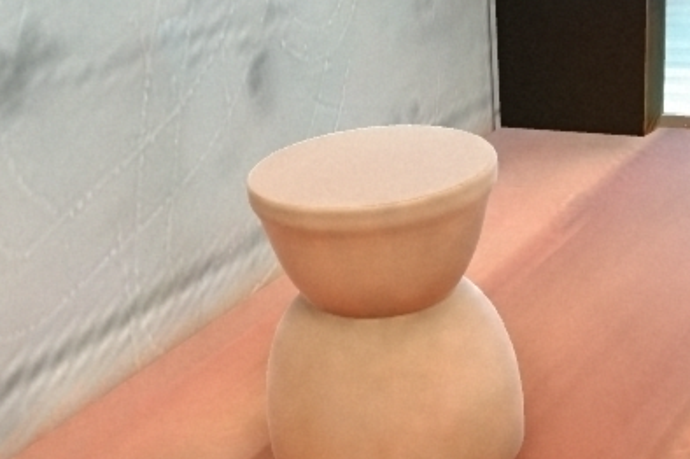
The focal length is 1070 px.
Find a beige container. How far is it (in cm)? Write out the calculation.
Pixel: (366, 351)
Edge pixels: (277, 329), (493, 306)
Size in pixels = √((493 − 277)² + (329 − 306)²) = 217 px
Physical size ≈ 3.7 cm
Depth = focal length × physical size / size in pixels = 1070 × 3.7 / 217 = 18.2 cm
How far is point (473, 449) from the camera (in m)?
0.175
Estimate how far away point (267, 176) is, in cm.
17.7
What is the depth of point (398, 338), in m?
0.171
